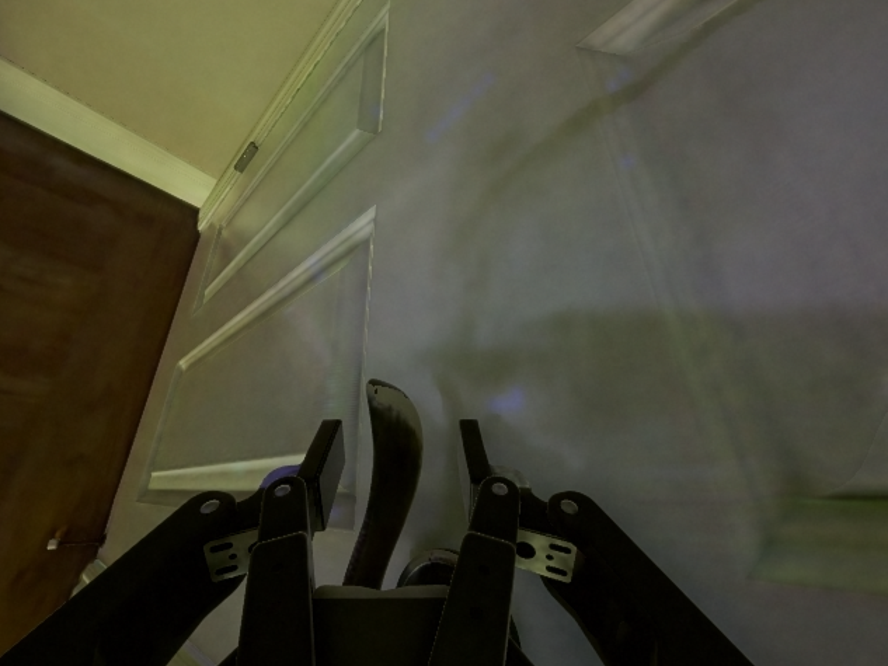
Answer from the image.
Which is closest to the gripper fingers — the surface at (x=334, y=560) or the surface at (x=681, y=132)?
Answer: The surface at (x=334, y=560)
left/right distance from the fingertips to the surface at (x=495, y=276)
(in cm)
Answer: 4.9 centimeters to the right
Is the surface at (x=495, y=276) beyond where the jaws end up after a 10 centimeters advance along their pointing direction? True or false?
Answer: False
